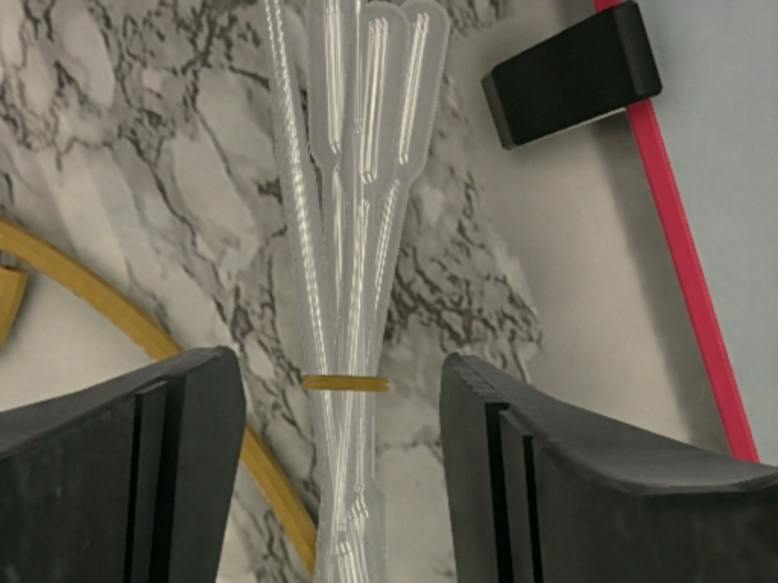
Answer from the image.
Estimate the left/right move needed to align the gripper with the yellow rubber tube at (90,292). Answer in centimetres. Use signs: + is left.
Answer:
5.9
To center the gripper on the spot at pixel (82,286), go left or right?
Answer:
left
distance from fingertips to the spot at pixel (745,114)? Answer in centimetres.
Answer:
8.1
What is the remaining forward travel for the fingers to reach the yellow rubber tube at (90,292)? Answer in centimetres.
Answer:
4.3
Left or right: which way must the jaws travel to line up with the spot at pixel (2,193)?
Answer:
left
